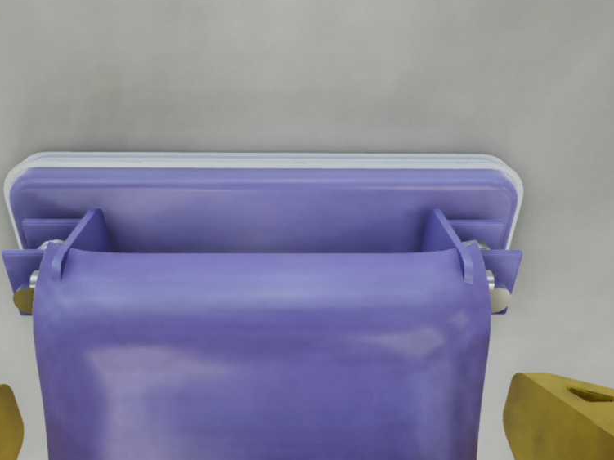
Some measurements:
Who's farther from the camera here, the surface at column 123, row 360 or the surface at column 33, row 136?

The surface at column 33, row 136, by depth.

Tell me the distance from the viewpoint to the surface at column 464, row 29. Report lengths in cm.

About 9.1 centimetres from the camera.

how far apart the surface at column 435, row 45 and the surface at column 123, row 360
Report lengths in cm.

It comes to 7.8 centimetres.

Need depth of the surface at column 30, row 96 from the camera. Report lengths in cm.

9.2 centimetres or so.

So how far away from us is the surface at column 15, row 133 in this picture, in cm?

I'd estimate 9.5 centimetres.

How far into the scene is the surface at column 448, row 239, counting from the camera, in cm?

I'd say 8.6 centimetres.

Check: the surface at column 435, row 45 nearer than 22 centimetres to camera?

Yep.

